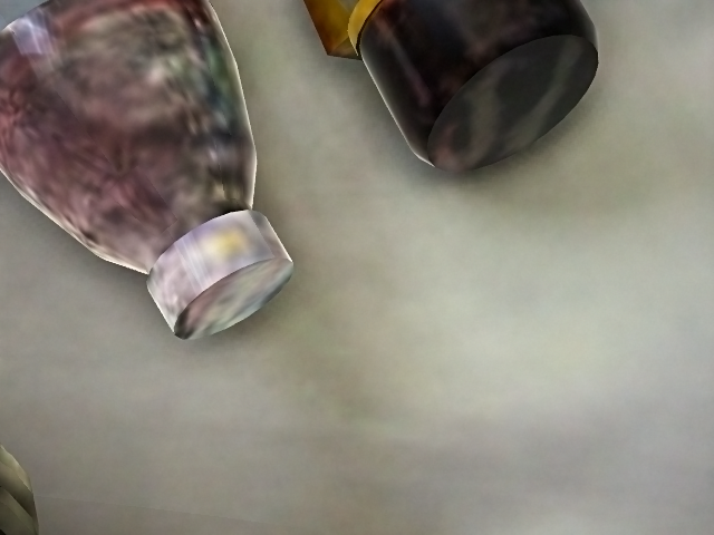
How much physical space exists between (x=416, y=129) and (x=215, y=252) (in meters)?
0.062

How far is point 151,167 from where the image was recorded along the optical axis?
483mm

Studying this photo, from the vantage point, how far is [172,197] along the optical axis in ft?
1.591

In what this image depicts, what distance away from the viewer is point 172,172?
19.06 inches

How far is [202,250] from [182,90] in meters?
0.035

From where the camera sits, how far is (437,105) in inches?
20.04

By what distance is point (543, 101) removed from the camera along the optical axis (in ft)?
1.742

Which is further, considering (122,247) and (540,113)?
(540,113)

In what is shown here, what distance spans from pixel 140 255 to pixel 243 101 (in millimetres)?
43

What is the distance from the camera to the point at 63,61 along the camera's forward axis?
0.485 metres

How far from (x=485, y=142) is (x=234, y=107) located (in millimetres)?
66

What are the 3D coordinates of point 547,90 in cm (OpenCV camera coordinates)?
(4.3, -4.0, 52.7)

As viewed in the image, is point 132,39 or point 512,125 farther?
point 512,125

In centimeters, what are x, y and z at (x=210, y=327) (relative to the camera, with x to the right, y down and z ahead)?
(-3.2, 1.3, 49.9)

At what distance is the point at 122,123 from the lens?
19.03 inches

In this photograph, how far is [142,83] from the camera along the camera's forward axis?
48.5cm

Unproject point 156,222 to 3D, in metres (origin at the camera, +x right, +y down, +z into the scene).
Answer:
(-0.042, -0.009, 0.486)

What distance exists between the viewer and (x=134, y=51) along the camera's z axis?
48.6cm

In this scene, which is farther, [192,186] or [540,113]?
[540,113]

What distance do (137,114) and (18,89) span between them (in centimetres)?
2.7
